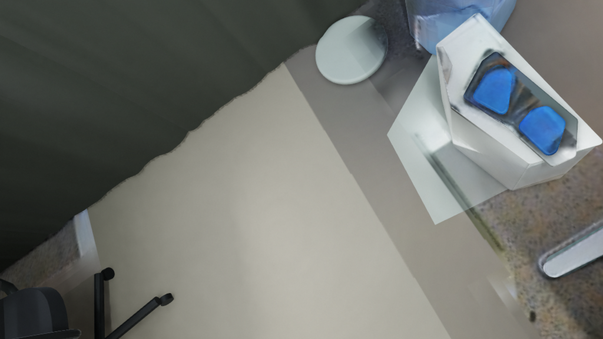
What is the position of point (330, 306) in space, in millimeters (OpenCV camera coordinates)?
(101, 489, 1341)

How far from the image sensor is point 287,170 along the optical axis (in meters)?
1.533

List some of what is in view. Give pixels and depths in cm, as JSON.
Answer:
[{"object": "grey lid", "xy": [340, 47], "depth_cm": 153.7}]

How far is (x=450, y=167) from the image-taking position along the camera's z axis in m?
1.294

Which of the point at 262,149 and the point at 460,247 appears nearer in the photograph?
the point at 460,247

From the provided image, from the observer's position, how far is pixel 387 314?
1.263 metres

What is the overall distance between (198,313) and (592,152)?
1.506 metres

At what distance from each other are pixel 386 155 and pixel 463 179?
0.278 meters

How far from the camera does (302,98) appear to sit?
5.204 feet

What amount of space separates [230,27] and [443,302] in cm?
118.5

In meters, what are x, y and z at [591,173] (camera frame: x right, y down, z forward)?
(0.873, 0.012, 1.136)

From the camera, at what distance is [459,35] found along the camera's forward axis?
3.330 ft

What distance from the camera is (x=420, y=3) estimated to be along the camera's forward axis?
1198 millimetres

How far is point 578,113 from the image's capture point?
118.6 cm

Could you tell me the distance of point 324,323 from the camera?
1.334m

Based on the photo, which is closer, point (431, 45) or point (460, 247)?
point (460, 247)

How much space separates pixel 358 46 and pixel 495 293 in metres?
1.009

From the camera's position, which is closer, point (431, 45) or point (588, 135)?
point (588, 135)
